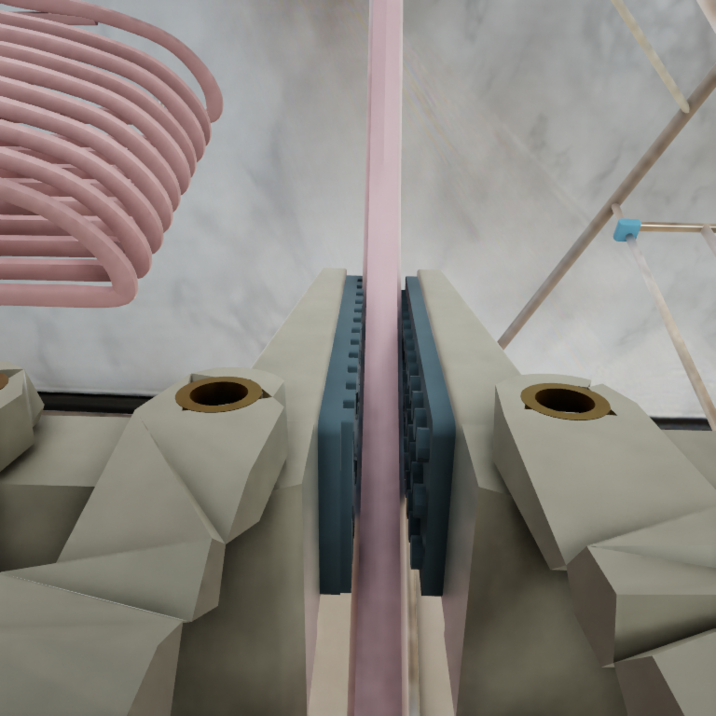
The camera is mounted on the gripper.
further back: the metal drying rack near (626,226) or the spot at pixel (434,571): The metal drying rack near (626,226)
further back: the spot at pixel (214,97) or the spot at pixel (704,29): The spot at pixel (704,29)
further back: the spot at pixel (570,114) or the spot at pixel (146,351): The spot at pixel (146,351)
further back: the spot at pixel (560,236) or the spot at pixel (591,349): The spot at pixel (591,349)
Distance (the metal drying rack near (626,226), the spot at pixel (704,29)): 21 cm
